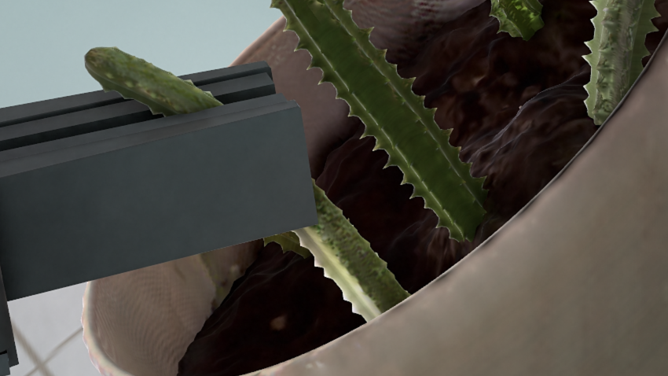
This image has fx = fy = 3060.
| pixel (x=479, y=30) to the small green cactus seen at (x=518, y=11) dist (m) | 0.021 |
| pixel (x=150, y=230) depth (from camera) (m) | 0.543 |
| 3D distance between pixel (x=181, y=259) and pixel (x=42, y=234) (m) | 0.115 |
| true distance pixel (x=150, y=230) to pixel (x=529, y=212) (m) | 0.068 |
